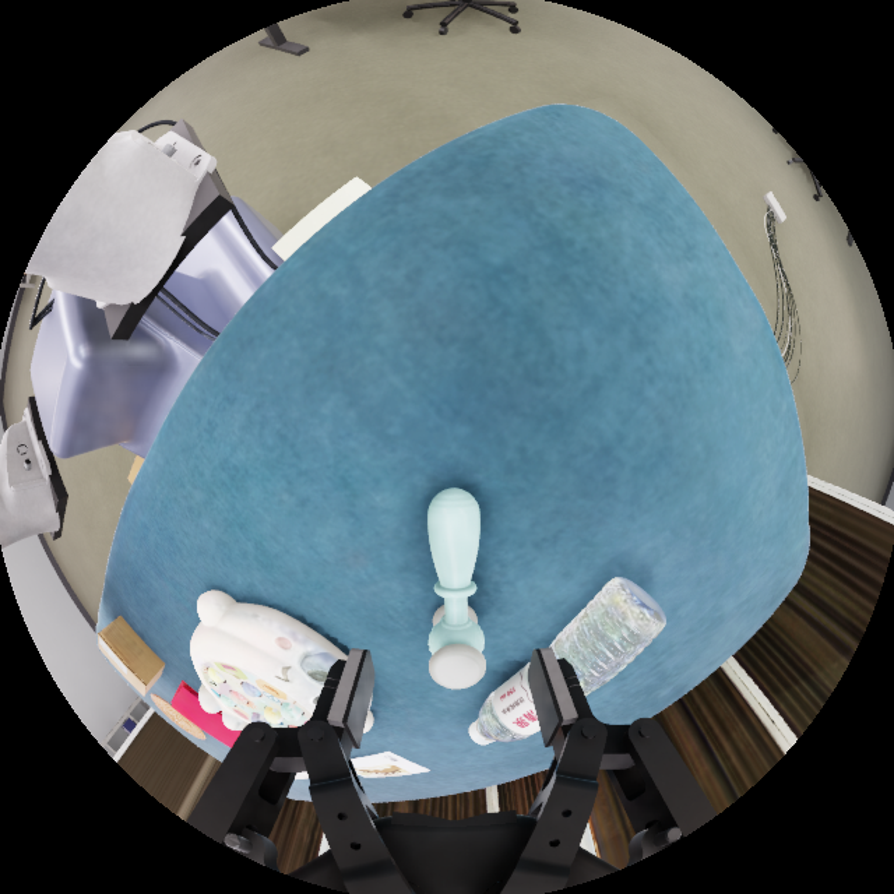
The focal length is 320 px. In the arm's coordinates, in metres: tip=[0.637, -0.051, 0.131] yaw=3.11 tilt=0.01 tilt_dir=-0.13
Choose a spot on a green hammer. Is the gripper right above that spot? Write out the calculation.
Green hammer: at (460, 516)
Going straight down, the gripper lands at: (451, 569)
Offset right in the picture ≈ 0.005 m
Offset up in the picture ≈ 0.033 m
Picture right, in the arm's axes = (cos(yaw), sin(yaw)) = (cos(3.11), sin(3.11)) = (-1.000, 0.032)
Picture up, in the arm's axes = (-sin(yaw), cos(yaw)) = (-0.032, -1.000)
Move = offset right * picture right + offset up * picture up = 0.005 * (-1.000, 0.032) + 0.033 * (-0.032, -1.000) = (-0.006, -0.033) m
New position = tip + move = (0.637, -0.051) + (-0.006, -0.033) = (0.631, -0.084) m
Length of the move = sqrt((-0.006)^2 + (-0.033)^2) = 0.034 m
Lined up (within 0.02 m)? 0.034 >= 0.02, so no
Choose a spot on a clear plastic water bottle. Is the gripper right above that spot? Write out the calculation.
Clear plastic water bottle: at (601, 627)
Going straight down, the gripper lands at: (451, 569)
Offset right in the picture ≈ 0.108 m
Offset up in the picture ≈ -0.056 m
Picture right, in the arm's axes = (cos(yaw), sin(yaw)) = (cos(3.11), sin(3.11)) = (-1.000, 0.032)
Picture up, in the arm's axes = (-sin(yaw), cos(yaw)) = (-0.032, -1.000)
Move = offset right * picture right + offset up * picture up = 0.108 * (-1.000, 0.032) + (-0.056) * (-0.032, -1.000) = (-0.106, 0.059) m
New position = tip + move = (0.637, -0.051) + (-0.106, 0.059) = (0.531, 0.008) m
Length of the move = sqrt((-0.106)^2 + 0.059^2) = 0.121 m
Lined up (within 0.02 m)? 0.121 >= 0.02, so no
